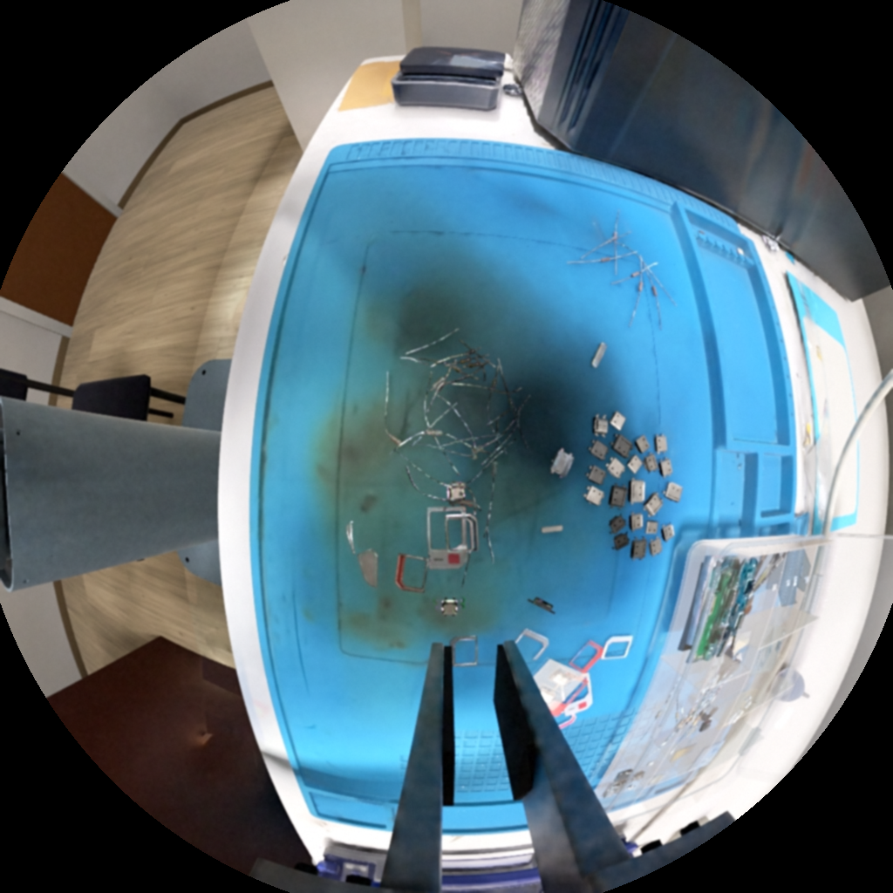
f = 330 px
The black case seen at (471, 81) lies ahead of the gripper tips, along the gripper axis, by 6 millimetres.
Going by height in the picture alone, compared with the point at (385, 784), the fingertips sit higher.
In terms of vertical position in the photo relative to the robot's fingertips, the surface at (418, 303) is further up.
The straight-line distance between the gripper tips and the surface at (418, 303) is 150 millimetres.
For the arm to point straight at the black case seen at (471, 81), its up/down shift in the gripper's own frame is 344 millimetres up.
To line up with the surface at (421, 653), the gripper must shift left.
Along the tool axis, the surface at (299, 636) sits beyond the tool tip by 21 millimetres.
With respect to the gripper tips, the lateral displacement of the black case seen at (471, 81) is 8 millimetres right.
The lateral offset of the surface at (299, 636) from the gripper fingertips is 77 millimetres left.
